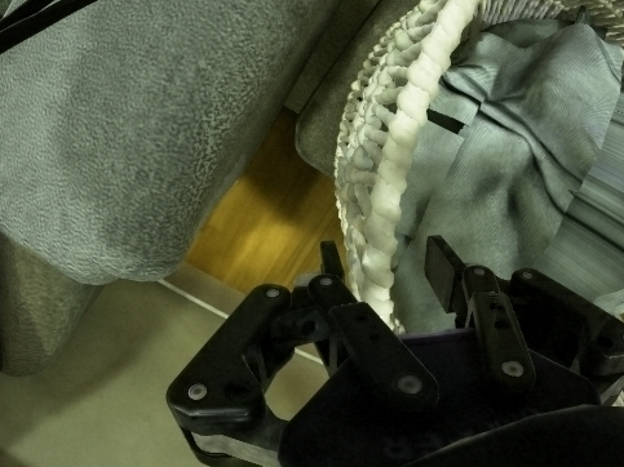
- What's the depth of pixel 60,116 in this frame (cm)?
- around 20.4 centimeters
- What's the depth of pixel 217,231 in this frame (cm)?
- around 93.8 centimeters
- What's the depth of the white woven basket located at 454,7 in this frame (cm)?
- around 11.5 centimeters
- What's the depth of pixel 195,449 in this frame (cm)?
- around 7.8 centimeters
- What's the depth of pixel 379,354 in this frame (cm)?
- around 8.0 centimeters
